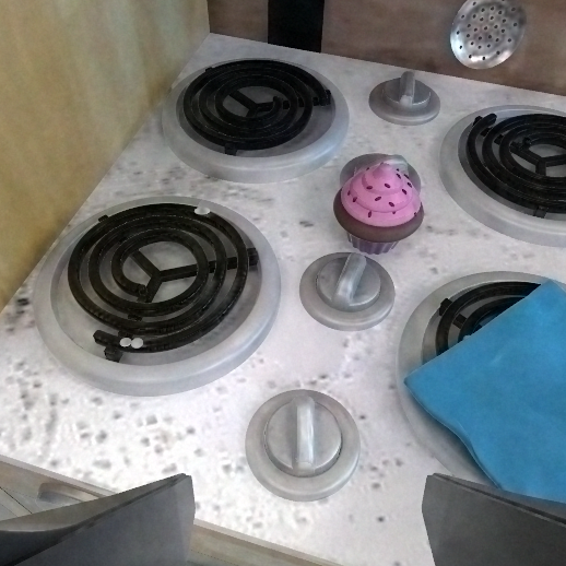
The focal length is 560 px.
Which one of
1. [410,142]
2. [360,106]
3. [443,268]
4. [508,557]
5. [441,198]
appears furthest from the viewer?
[360,106]

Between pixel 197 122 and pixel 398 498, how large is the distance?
271 millimetres

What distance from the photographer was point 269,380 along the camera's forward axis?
0.934ft

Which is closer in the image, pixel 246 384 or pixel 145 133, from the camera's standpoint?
pixel 246 384

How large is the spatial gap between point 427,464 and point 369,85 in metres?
0.308

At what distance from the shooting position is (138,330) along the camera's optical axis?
282mm

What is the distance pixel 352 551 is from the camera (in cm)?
23.4

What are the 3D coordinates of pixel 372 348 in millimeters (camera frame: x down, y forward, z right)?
(35, 297, 48)

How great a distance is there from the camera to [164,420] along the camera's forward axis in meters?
0.271

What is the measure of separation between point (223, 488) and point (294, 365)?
72 mm

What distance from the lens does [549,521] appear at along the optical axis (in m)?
0.068

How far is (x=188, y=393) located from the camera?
0.917ft

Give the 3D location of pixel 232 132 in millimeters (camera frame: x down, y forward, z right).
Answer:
(-102, 383, -34)

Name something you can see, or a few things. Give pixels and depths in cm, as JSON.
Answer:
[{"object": "silver utensil", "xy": [515, 3], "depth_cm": 40.0}, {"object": "stove knob", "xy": [316, 437], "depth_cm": 25.4}]

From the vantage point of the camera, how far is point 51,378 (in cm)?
28.4

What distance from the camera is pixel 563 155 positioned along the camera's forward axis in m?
0.379

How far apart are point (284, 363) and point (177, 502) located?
185mm

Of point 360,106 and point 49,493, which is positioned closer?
point 49,493
